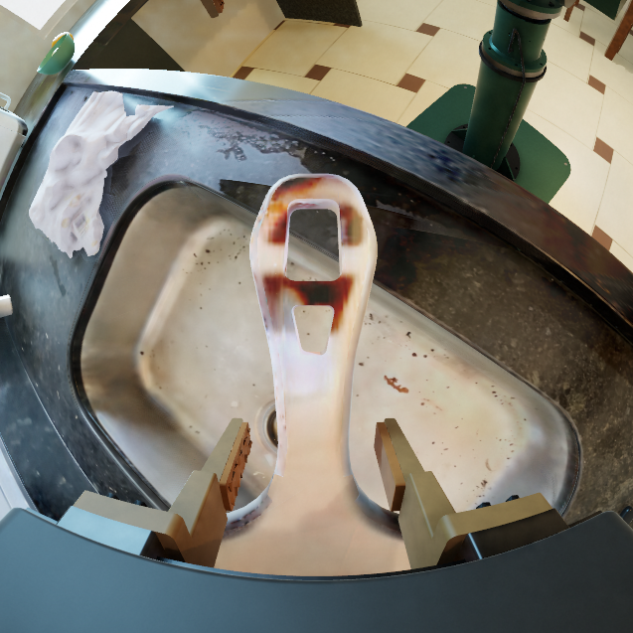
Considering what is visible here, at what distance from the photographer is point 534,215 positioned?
0.586 ft

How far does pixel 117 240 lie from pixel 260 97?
25.1cm

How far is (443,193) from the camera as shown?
204 mm

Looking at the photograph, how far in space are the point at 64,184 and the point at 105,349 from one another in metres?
0.258

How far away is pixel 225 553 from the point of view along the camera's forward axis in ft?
0.336

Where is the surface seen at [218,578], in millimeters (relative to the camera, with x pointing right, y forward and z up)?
(-15, 35, -40)

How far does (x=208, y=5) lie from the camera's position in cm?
9.3

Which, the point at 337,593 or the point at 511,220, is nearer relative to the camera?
the point at 337,593

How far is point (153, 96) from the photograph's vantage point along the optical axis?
0.326 m

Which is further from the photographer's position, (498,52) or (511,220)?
(498,52)

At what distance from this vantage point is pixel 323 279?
1.323ft

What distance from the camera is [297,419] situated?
0.327ft

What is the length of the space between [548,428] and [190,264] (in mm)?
514

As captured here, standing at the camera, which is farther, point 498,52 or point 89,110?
point 498,52

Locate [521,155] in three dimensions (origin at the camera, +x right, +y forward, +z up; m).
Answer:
(0.644, 0.753, 0.506)

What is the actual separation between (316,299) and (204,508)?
0.071 metres

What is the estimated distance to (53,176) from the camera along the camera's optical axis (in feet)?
1.016
